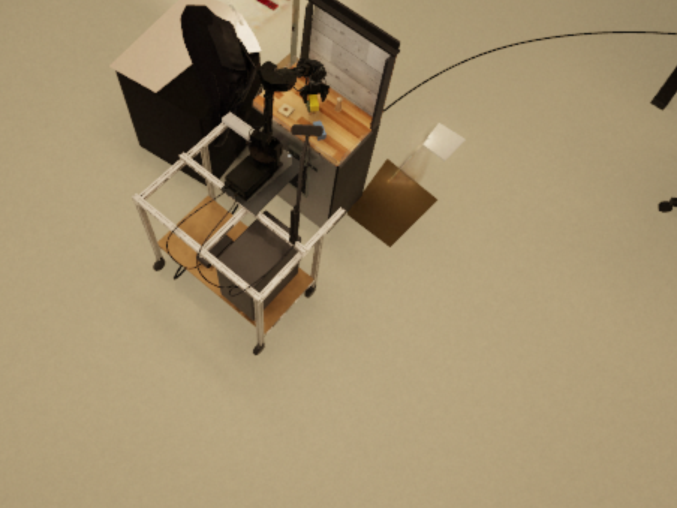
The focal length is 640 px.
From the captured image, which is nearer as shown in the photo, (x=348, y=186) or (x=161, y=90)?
(x=161, y=90)

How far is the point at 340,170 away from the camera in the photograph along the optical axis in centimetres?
222.6

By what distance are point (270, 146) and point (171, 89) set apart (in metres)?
0.571

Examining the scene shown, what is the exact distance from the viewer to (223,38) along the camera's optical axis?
2361mm

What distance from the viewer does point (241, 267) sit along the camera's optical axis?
2043mm

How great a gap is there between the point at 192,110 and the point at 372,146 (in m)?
0.666

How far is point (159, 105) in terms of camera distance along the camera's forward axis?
232.9cm

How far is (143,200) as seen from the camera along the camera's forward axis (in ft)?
6.635

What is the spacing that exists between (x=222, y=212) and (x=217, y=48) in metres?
0.610

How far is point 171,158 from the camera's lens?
2.656 metres

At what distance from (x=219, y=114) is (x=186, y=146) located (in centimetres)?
27.5

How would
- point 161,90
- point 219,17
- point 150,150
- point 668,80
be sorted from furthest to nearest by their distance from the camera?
point 668,80
point 150,150
point 219,17
point 161,90

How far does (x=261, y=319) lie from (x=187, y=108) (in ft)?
2.633

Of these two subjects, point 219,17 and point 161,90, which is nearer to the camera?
point 161,90

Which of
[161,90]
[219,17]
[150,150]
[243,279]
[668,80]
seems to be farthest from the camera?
[668,80]

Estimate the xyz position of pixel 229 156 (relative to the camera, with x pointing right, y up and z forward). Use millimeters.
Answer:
(-463, 412, 2682)

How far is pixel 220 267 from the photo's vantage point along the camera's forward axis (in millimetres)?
1952

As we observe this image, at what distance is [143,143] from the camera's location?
2696 millimetres

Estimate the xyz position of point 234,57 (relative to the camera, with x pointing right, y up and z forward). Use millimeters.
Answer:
(-386, 723, 2320)

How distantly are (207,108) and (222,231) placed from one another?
0.518 m

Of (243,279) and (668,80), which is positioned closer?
(243,279)

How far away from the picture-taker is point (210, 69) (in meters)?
2.305

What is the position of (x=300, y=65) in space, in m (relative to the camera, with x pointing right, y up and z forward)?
(-0.118, 0.571, 1.911)
